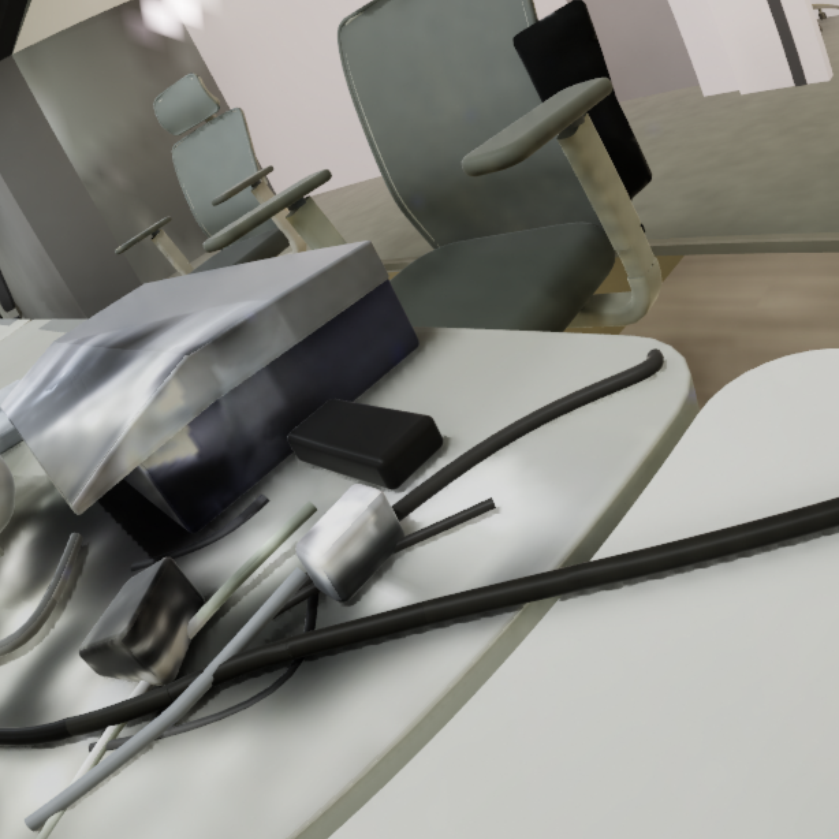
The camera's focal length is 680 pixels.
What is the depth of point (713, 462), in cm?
14.5
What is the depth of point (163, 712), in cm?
15.5
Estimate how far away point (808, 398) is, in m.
0.14
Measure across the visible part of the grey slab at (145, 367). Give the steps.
Physical span ~ 14.9 cm
Edge pixels: (32, 454), (295, 252)
Span in the image = sqrt((295 - 32)**2 + (454 - 252)**2) = 332 px
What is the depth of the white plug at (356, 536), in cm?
17.6
